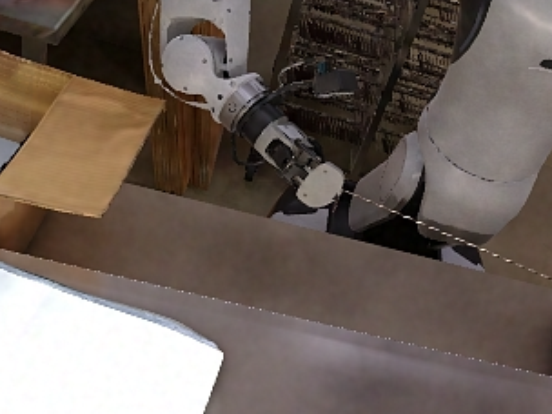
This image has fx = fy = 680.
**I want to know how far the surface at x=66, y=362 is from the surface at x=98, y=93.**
Approximately 40.7 cm.

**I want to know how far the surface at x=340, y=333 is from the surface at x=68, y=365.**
Approximately 30.8 cm.

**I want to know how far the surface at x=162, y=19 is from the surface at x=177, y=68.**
Approximately 7.4 cm.

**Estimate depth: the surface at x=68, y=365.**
Close to 69.8 cm.

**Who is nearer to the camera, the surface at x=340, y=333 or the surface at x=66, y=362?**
The surface at x=66, y=362 sits closer.

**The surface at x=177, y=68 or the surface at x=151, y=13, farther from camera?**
The surface at x=151, y=13 is further.

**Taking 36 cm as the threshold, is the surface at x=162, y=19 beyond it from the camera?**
Yes.

